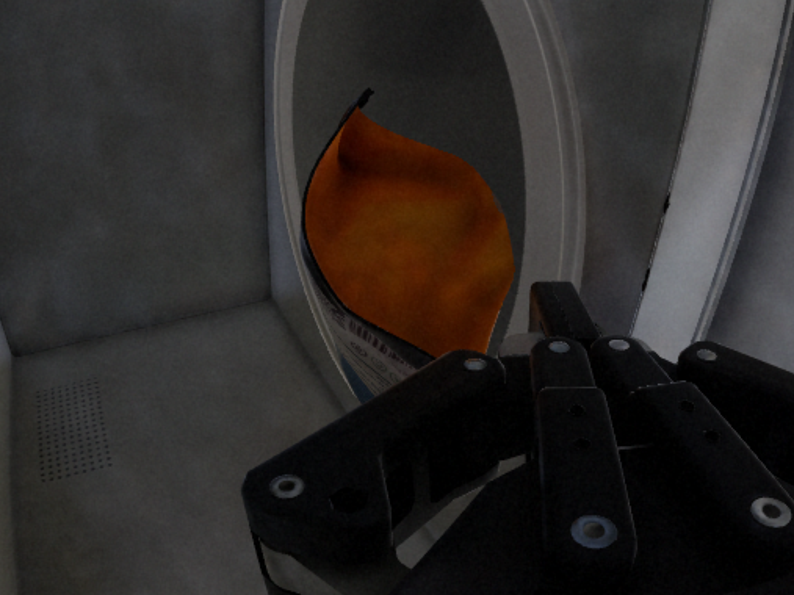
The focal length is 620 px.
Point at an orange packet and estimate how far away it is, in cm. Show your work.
Location: (389, 245)
Opposite edges: (305, 270), (491, 193)
Size in pixels = √((491 - 305)² + (270 - 193)²) = 201 px
Actual size ≈ 6.7 cm
Depth = focal length · actual size / size in pixels = 620 · 6.7 / 201 = 20.7 cm
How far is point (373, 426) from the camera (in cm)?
10.2
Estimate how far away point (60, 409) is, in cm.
36.1
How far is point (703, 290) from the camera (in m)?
0.172
